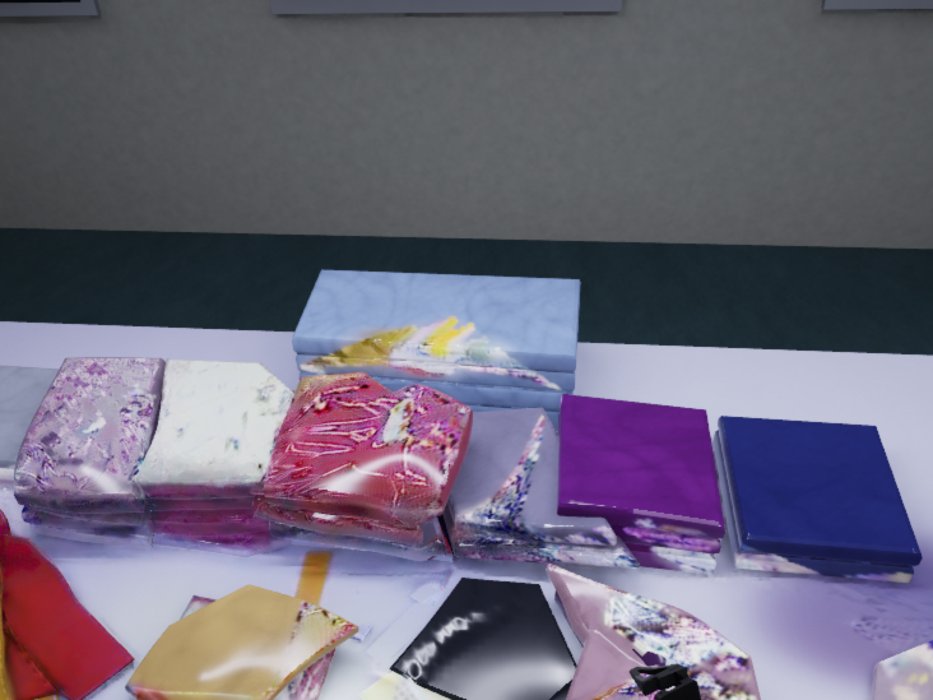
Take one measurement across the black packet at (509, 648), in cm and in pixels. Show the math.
True size ~ 29.5 cm
Edge pixels: (433, 615), (573, 676)
Size in pixels = sqrt((573 - 433)**2 + (676 - 615)**2) = 153 px
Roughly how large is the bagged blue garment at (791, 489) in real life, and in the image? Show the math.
True size ~ 33.7 cm
Edge pixels: (729, 485), (901, 496)
Size in pixels = sqrt((901 - 729)**2 + (496 - 485)**2) = 172 px
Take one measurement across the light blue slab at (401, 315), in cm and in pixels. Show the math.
True size ~ 66.0 cm
Edge pixels: (303, 309), (578, 326)
Size in pixels = sqrt((578 - 303)**2 + (326 - 309)**2) = 276 px
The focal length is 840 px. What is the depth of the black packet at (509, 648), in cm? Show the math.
Depth = focal length * true size / size in pixels = 840 * 29.5 / 153 = 162.0 cm
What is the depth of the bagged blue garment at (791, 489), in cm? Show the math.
Depth = focal length * true size / size in pixels = 840 * 33.7 / 172 = 164.6 cm
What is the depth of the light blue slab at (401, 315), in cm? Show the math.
Depth = focal length * true size / size in pixels = 840 * 66.0 / 276 = 200.9 cm
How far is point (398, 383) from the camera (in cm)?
199.4
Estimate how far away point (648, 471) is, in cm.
170.9
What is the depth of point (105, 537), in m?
1.79
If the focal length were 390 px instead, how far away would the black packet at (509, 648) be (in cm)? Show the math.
Depth = focal length * true size / size in pixels = 390 * 29.5 / 153 = 75.2 cm
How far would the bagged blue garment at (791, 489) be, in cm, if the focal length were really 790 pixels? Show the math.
Depth = focal length * true size / size in pixels = 790 * 33.7 / 172 = 154.8 cm
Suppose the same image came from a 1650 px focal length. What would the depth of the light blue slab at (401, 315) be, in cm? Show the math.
Depth = focal length * true size / size in pixels = 1650 * 66.0 / 276 = 394.6 cm
